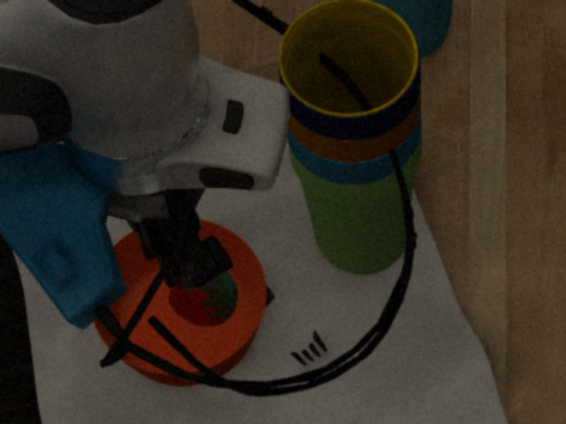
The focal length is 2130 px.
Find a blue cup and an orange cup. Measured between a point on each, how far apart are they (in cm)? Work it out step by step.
Blue cup: at (362, 169), depth ≈ 135.2 cm
Orange cup: at (335, 147), depth ≈ 132.7 cm
Gap across the image ≈ 1.9 cm
Depth gap = 135.2 - 132.7 = 2.5 cm
Straight-line distance = √(gap across the image² + depth gap²) = √(1.9² + 2.5²) = 3.1 cm
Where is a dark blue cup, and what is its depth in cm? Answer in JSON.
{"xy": [379, 119], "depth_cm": 130.4}
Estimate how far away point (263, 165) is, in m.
1.214
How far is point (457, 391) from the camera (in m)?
1.456
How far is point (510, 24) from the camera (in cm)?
160.3
